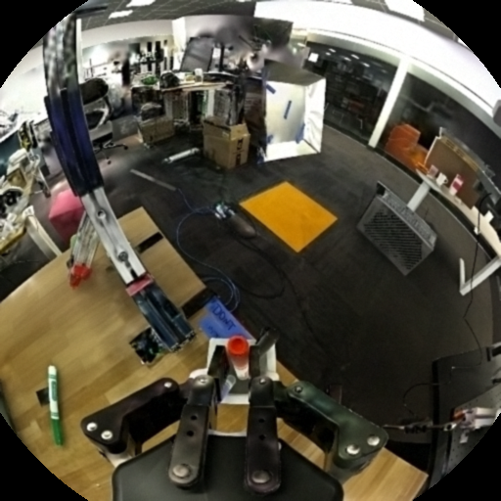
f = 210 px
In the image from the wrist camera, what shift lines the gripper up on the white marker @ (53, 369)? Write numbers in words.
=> three hundred nine millimetres to the left, one hundred fifteen millimetres down
